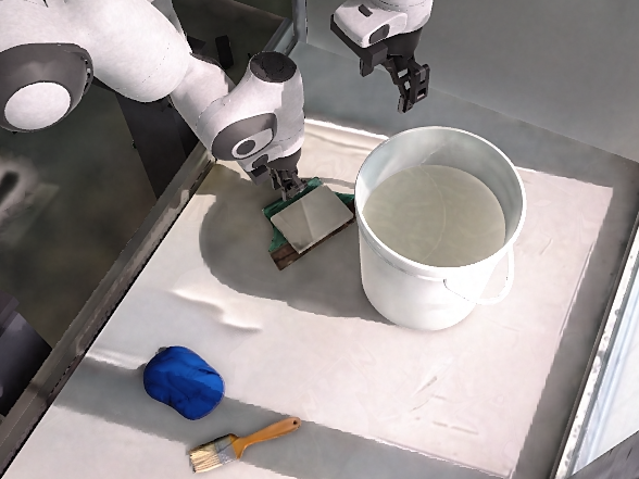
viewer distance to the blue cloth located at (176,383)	117 cm
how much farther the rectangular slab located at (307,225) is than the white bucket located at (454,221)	18 cm
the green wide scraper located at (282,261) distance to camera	132 cm
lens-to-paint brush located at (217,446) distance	115 cm
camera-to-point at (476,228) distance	115 cm
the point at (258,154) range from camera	116 cm
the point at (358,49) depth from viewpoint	95 cm
